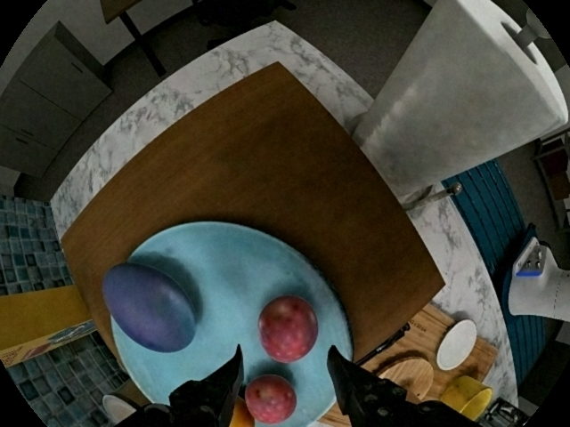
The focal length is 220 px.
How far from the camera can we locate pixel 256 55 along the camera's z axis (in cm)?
37.6

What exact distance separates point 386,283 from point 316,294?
0.242ft

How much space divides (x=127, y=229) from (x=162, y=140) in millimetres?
109

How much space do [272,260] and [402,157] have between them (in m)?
0.174

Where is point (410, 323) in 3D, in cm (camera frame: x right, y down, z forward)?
(21.1, 18.5, 29.8)

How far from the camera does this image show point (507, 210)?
1.333ft

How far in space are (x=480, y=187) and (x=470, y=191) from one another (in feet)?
0.157

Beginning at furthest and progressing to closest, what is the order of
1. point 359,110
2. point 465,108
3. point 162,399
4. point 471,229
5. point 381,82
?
point 381,82 > point 471,229 > point 359,110 > point 162,399 > point 465,108

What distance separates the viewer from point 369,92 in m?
1.296

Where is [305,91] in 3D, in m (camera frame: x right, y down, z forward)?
(0.022, -0.137, 0.220)

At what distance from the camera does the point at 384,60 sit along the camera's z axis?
133.7 centimetres

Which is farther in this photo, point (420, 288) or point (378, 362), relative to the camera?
point (378, 362)

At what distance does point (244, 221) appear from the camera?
0.204 m

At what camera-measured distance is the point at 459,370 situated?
0.921 feet

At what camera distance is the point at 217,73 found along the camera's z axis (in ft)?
1.218

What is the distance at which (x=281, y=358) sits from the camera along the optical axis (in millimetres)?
150

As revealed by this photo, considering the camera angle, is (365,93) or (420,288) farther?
(365,93)
